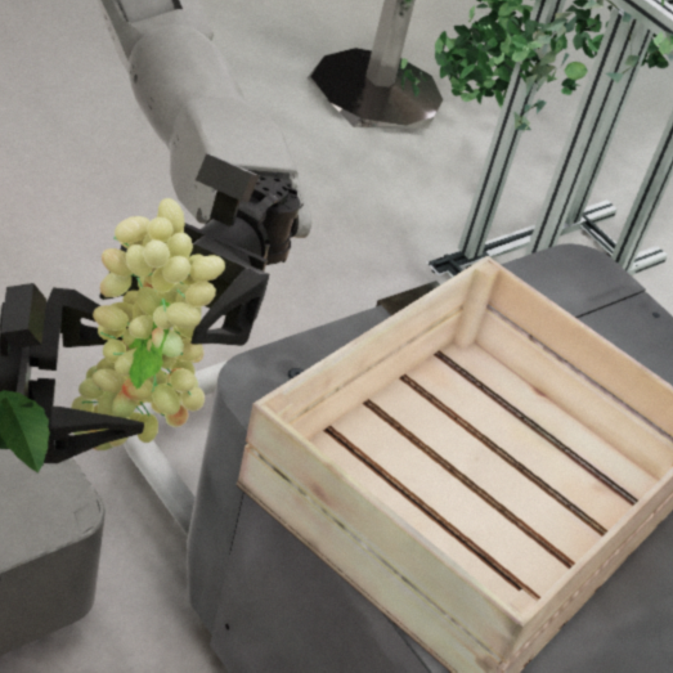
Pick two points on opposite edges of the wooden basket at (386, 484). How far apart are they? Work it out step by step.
Actual size ≈ 40.1 cm
Edge pixels: (351, 341), (614, 570)
Apparent size = sqrt((614 - 351)^2 + (570 - 341)^2) = 349 px
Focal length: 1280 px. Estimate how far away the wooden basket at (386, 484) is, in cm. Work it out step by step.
Distance = focal length * actual size / apparent size = 1280 * 40.1 / 349 = 147.1 cm
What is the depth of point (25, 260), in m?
2.329
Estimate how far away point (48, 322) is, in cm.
105.9
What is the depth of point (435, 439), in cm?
159.0
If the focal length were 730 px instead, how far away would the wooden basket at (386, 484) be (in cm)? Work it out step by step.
Distance = focal length * actual size / apparent size = 730 * 40.1 / 349 = 83.9 cm
